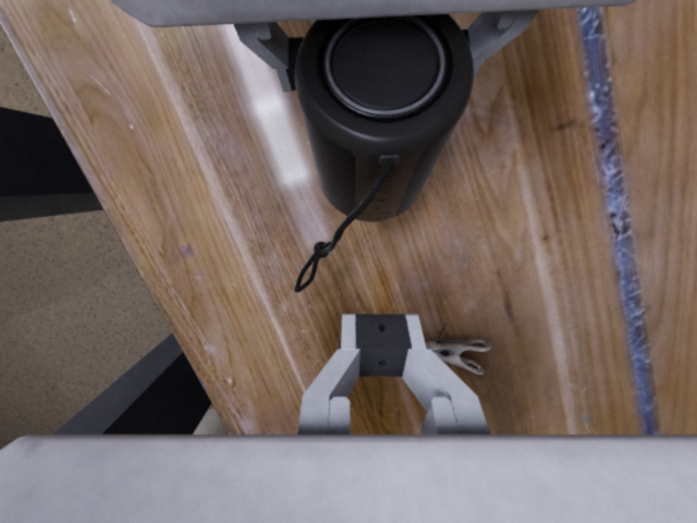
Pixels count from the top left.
The left-right offset of the gray clothespin at (453, 351) with respect to the end effector is 99 millimetres to the right.
Aligning the TCP with the spot at pixel (555, 374) requires a shift to the right.
Measured left/right from the fingertips, the spot at pixel (494, 343) sits 149 millimetres to the right.
The distance from the fingertips to the spot at pixel (382, 65) is 107 millimetres.
The gripper's remaining advance to be level with the gray clothespin at (453, 351) is 105 millimetres.
